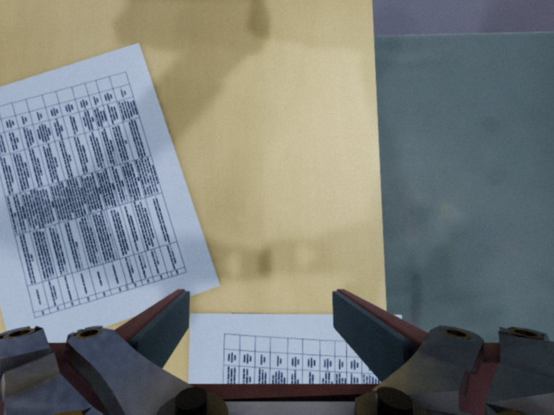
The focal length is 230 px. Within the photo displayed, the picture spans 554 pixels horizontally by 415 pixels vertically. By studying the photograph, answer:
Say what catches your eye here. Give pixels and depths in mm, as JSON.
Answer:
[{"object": "printed sheet", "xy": [66, 252], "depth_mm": 208}]

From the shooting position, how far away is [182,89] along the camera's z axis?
240mm

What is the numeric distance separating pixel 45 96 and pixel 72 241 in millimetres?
160

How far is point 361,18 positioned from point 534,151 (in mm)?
645

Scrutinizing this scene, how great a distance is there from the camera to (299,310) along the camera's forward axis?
0.240 m

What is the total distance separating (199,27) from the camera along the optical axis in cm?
24.8

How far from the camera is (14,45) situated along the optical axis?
0.218 m

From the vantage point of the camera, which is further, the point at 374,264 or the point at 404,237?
the point at 404,237

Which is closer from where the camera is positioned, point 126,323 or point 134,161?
point 126,323

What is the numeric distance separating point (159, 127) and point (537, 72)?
0.917 meters

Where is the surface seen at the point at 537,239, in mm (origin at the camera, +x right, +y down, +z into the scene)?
(601, 76, 626)

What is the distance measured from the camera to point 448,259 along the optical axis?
593mm

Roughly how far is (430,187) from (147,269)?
24.88 inches

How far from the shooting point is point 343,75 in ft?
0.875

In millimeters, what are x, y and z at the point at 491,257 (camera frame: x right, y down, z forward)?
(490, 118, 607)

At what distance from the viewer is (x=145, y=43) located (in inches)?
9.38

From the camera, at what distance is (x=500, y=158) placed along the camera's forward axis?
63.1 centimetres

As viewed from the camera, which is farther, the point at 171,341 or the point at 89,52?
the point at 89,52
